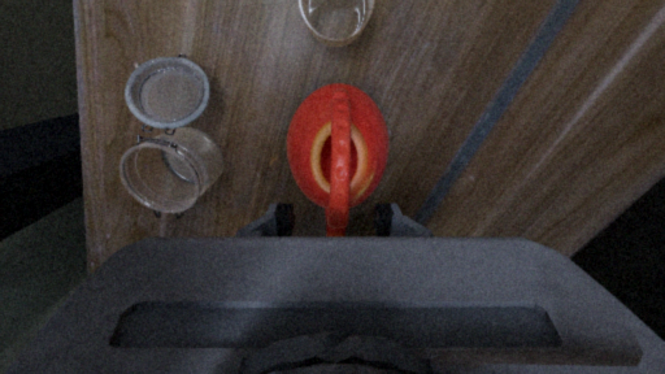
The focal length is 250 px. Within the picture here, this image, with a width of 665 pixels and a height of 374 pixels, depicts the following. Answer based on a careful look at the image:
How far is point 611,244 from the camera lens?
0.37m

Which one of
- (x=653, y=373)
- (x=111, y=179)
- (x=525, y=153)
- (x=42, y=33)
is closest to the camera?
(x=653, y=373)

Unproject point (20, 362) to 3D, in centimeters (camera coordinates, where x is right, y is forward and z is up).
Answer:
(-8.9, 7.1, -5.0)

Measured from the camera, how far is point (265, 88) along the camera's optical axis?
293 millimetres

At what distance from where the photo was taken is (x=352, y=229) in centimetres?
38.6

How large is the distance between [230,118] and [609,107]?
0.46 metres

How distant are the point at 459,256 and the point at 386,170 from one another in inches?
9.38

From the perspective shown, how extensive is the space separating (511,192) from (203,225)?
452mm

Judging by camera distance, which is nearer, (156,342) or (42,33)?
(156,342)

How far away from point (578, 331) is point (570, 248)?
446 millimetres

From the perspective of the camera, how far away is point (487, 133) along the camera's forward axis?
0.32m

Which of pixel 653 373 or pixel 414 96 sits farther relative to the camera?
pixel 414 96

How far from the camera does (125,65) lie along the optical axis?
0.28 m

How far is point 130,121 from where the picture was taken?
311 mm

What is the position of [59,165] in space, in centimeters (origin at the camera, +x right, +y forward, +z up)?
(-62.2, 57.3, 4.9)

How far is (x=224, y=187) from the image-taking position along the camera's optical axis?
0.35m

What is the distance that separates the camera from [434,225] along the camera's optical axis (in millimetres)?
381
